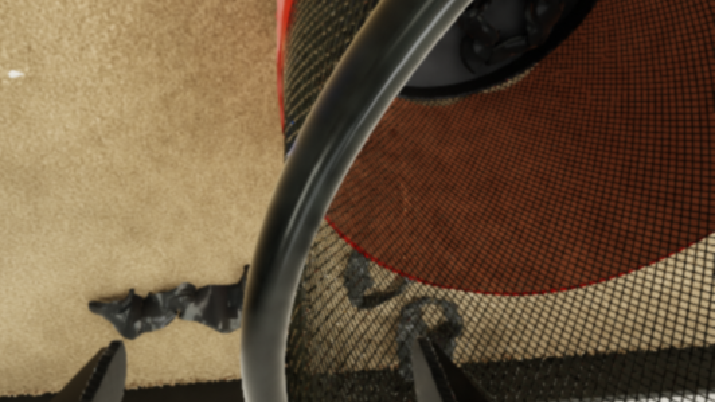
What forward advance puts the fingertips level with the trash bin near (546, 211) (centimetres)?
About 17.1 cm.
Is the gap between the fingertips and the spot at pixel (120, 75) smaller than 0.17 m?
No.
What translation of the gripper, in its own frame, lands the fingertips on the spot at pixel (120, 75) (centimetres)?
In the end effector's own frame, reaching the spot at pixel (120, 75) takes a move of 9.3 cm left, 2.6 cm down and 26.6 cm forward.
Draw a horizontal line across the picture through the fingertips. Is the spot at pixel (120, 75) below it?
No.
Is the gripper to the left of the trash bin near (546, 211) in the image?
Yes.
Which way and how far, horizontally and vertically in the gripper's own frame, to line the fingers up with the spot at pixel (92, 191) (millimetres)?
The gripper should go 124 mm left and 107 mm down.
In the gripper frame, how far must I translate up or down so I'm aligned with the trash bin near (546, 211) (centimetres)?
It's 6.4 cm down in the gripper's frame.
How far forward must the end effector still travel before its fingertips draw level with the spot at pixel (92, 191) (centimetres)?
27.8 cm more.
